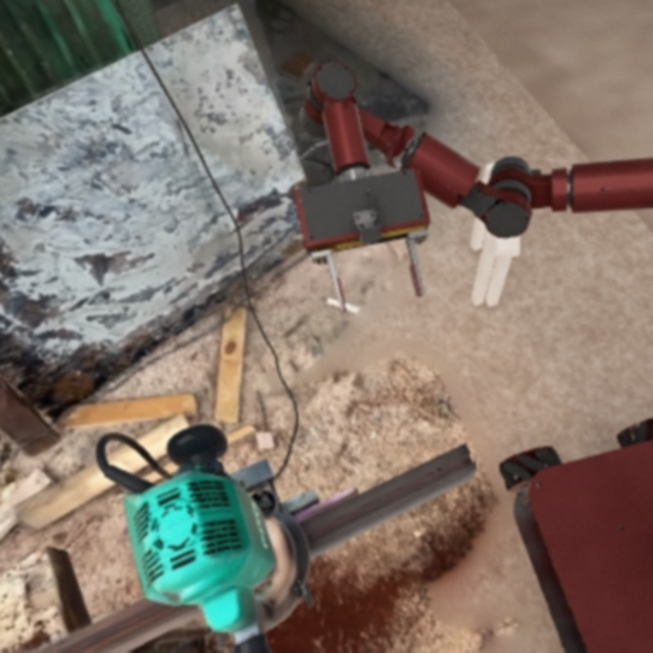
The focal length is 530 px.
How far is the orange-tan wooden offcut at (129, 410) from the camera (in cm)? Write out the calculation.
True size ≈ 44.1 cm
Opposite edges: (62, 422), (194, 400)
Size in pixels = √((194 − 62)² + (422 − 400)²) = 134 px
Depth = focal length × true size ÷ size in pixels = 530 × 44.1 ÷ 134 = 174.4 cm
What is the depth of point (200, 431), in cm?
60.8
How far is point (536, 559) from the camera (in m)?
1.37
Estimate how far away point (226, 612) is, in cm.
48.2
